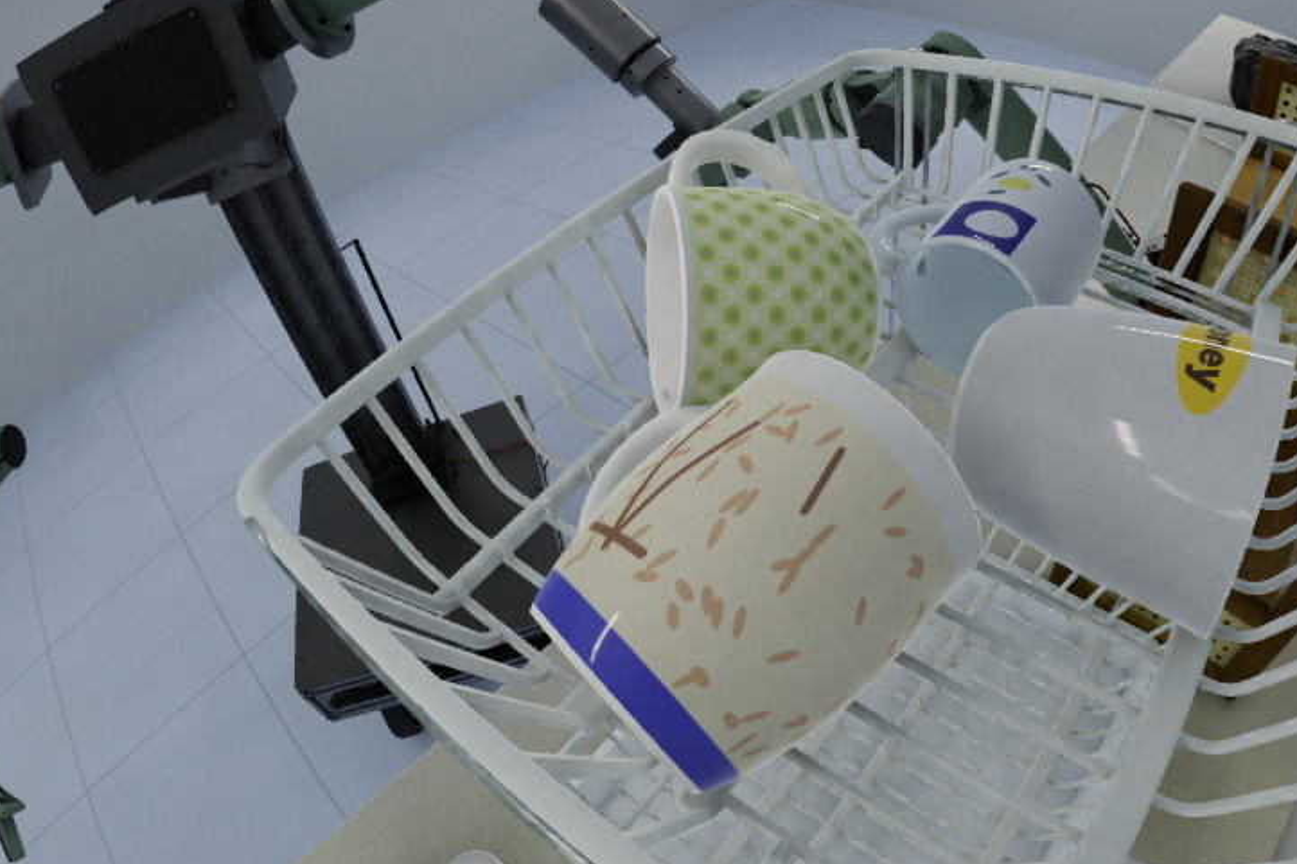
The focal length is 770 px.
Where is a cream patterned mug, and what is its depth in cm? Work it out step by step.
Pixel: (802, 521)
Opposite edges: (607, 702), (903, 406)
Apparent size = √((903 - 607)² + (702 - 406)²) = 419 px
Actual size ≈ 9.1 cm
Depth = focal length · actual size / apparent size = 770 · 9.1 / 419 = 16.7 cm
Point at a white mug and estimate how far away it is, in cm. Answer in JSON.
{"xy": [1073, 397], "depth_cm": 17.6}
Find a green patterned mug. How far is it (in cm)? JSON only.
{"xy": [730, 248], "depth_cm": 22.4}
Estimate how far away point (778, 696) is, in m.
0.154
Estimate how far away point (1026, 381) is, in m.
0.187
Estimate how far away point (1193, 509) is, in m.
0.151
